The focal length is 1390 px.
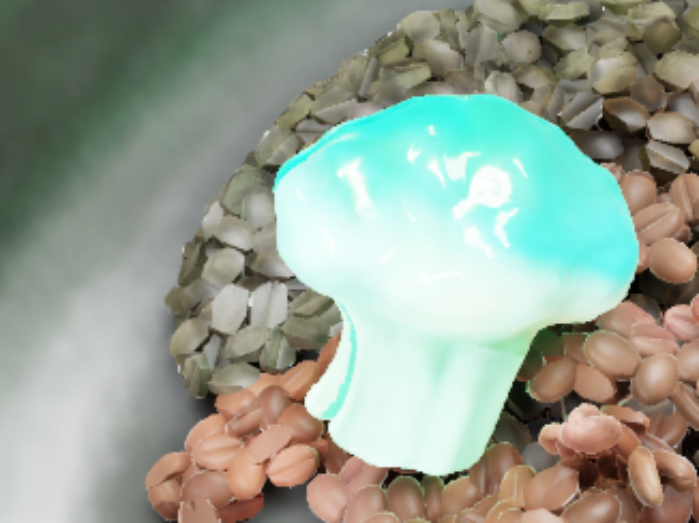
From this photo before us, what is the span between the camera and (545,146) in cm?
21.1

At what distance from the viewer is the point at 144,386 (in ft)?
0.875

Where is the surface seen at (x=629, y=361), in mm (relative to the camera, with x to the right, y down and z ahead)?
(46, 16, 228)

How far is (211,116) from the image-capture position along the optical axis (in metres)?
0.283

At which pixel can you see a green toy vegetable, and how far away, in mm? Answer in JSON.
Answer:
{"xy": [489, 215], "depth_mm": 203}

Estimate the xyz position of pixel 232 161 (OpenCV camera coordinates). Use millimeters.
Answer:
(-23, -20, 283)

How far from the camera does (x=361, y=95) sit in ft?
0.915

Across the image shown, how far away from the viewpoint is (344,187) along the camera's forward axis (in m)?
0.207

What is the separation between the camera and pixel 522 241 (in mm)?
202

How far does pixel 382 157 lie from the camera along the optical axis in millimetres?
208

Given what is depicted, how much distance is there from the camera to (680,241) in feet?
0.803
